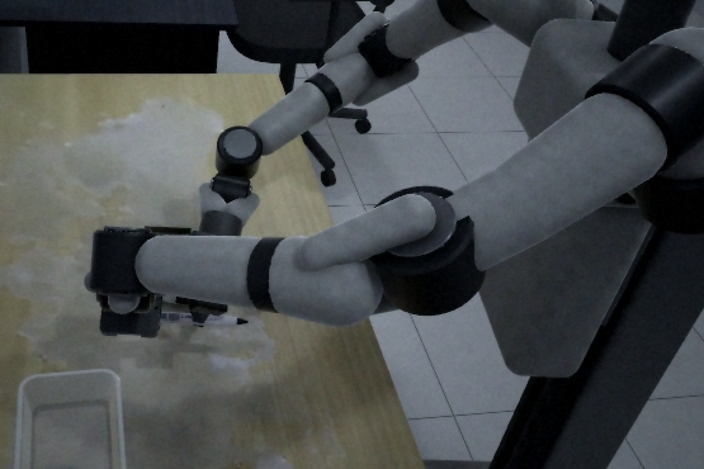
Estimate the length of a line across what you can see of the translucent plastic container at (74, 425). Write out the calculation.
Actual span: about 11.8 cm
Edges: (15, 446), (124, 439)
Span in pixels = sqrt((124 - 15)^2 + (446 - 439)^2) = 109 px
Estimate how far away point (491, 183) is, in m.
0.62
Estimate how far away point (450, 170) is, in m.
2.76
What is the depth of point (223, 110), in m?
1.56
